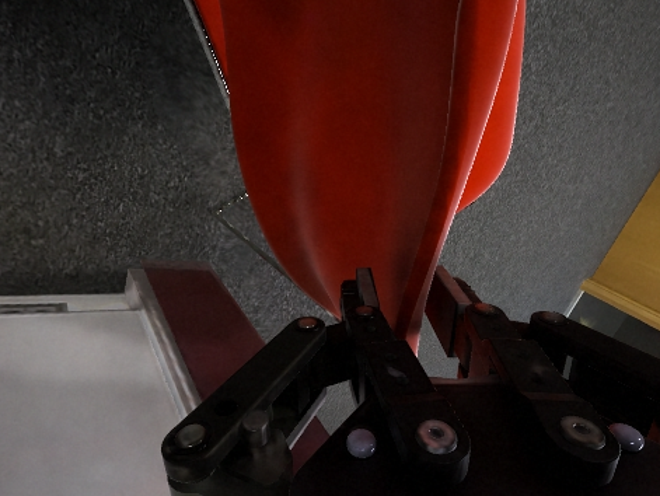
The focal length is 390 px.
Give the depth of the point at (167, 34) relative to the camera. Report lengths in cm. Digits only.

70.0

Give the depth of the point at (237, 397) relative to the camera. Report lengths in cm. Digits only.

8.8

dist the point at (601, 442) to the point at (423, 111)? Report lengths in cm. Digits only.

10.6

Looking at this photo, is the point at (227, 362) farther from the camera than the point at (259, 27)?

Yes

Estimate the camera's range to the point at (423, 111). Report lengths in cm. Digits only.

13.4

